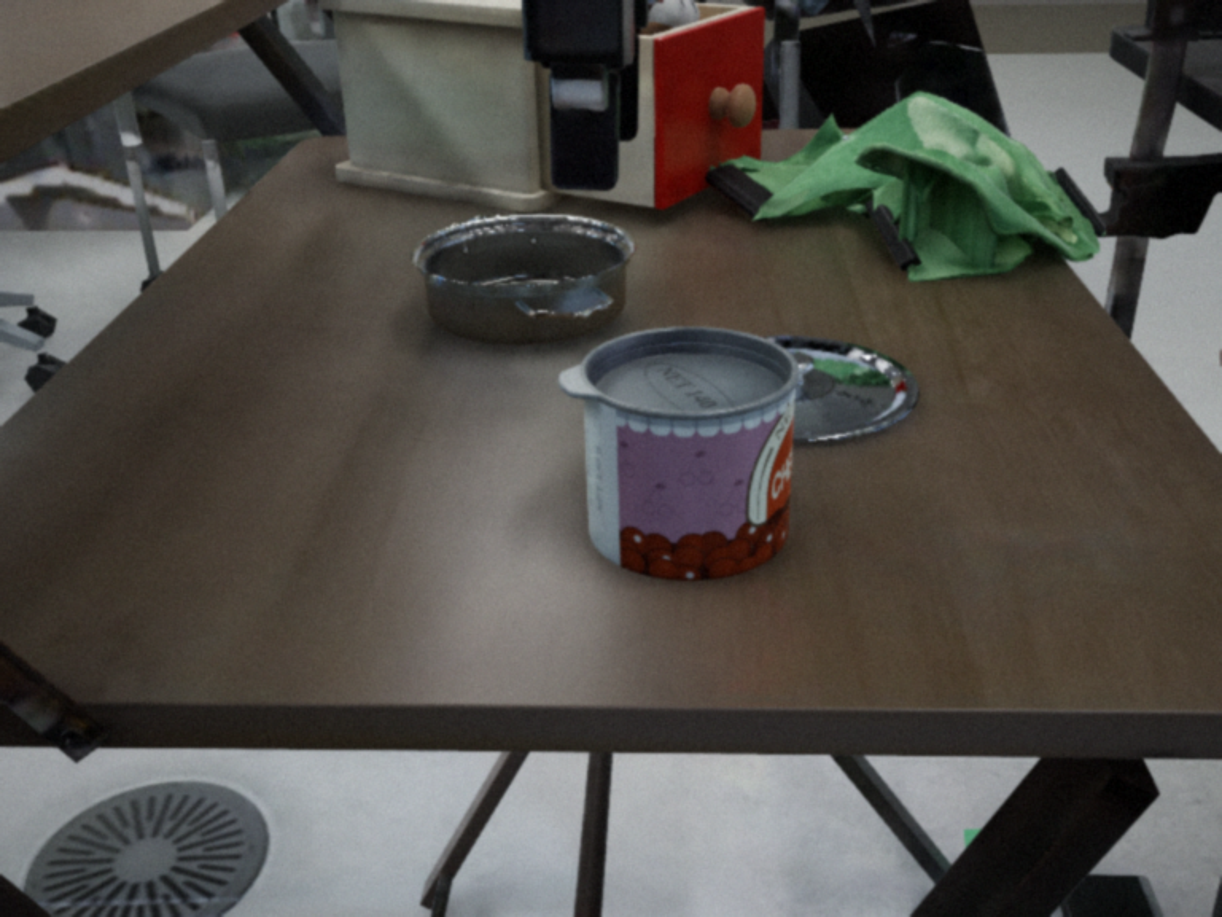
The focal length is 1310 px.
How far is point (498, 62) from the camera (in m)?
0.705
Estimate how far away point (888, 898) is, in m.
1.213
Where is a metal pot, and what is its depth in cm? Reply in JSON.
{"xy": [494, 271], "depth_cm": 62.6}
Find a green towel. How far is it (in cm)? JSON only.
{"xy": [993, 191], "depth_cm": 60.9}
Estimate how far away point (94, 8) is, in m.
0.597
